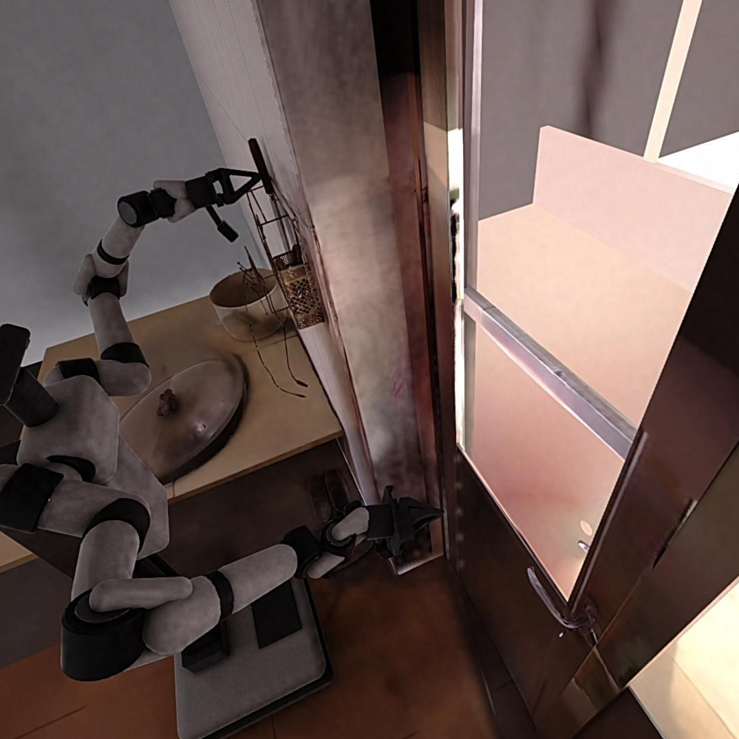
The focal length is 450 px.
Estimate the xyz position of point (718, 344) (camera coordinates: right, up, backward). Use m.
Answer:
(0.279, 0.021, -0.358)

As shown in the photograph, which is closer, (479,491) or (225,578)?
(225,578)

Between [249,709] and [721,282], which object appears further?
[249,709]

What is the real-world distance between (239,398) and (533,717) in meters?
1.406

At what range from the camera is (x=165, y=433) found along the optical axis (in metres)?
1.580

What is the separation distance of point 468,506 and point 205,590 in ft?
2.724

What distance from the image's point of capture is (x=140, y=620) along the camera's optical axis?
529 millimetres

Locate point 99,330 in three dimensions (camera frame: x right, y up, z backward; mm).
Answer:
(-624, 91, -1026)

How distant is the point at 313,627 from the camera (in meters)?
1.529

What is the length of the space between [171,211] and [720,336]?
925 millimetres

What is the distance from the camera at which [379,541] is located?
2.733 ft

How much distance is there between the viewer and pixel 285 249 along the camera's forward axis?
1.034m

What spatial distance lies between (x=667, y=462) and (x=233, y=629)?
1.542 m

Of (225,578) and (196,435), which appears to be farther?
(196,435)

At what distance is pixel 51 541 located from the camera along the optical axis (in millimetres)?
917

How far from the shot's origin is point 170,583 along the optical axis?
0.555m

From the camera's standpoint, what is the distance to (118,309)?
1.071 metres

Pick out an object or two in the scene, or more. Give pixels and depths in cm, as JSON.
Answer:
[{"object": "brown mesh basket", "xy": [301, 317], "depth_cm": 91.3}, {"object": "round greyish-brown cookware", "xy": [204, 453], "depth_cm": 158.2}, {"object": "wire wall rack", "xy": [259, 279], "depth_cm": 93.2}]
